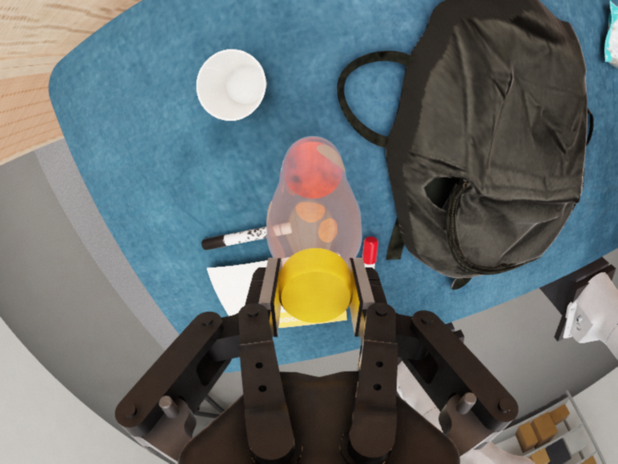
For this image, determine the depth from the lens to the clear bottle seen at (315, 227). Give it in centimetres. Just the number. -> 15.9
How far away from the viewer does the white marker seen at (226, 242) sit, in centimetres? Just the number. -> 43.7
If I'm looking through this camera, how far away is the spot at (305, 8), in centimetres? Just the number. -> 30.3
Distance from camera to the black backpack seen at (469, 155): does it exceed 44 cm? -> no
